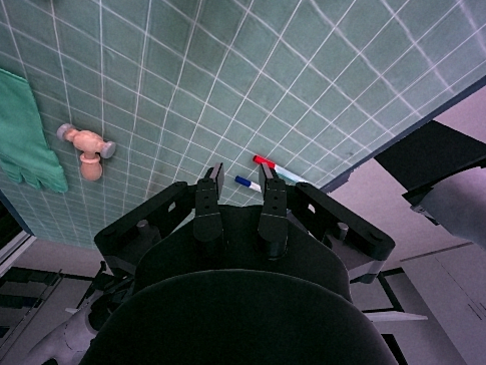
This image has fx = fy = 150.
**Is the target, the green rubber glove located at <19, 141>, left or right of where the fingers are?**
Left.

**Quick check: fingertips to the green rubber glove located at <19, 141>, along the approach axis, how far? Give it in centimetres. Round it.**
About 12 centimetres.

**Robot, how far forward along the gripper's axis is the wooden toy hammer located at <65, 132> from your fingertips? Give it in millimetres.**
About 104 millimetres.

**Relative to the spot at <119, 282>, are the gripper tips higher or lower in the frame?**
Higher.

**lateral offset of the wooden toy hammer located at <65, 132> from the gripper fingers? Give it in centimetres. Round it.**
29 centimetres to the left.

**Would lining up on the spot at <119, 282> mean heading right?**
No.

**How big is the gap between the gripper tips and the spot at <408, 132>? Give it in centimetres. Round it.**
About 32 centimetres.

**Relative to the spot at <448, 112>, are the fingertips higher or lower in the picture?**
Lower.

